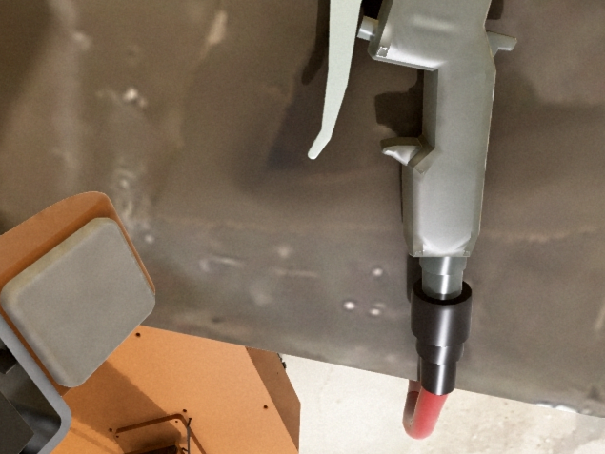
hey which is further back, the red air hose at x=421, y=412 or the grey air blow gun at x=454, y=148 the red air hose
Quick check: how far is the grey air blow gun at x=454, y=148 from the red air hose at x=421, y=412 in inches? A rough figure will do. 5 in
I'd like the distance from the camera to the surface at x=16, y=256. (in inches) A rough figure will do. 3 in
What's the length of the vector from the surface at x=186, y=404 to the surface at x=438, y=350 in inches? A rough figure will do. 40 in
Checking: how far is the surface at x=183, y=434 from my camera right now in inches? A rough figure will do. 43 in
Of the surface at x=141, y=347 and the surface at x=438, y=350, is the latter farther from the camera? no
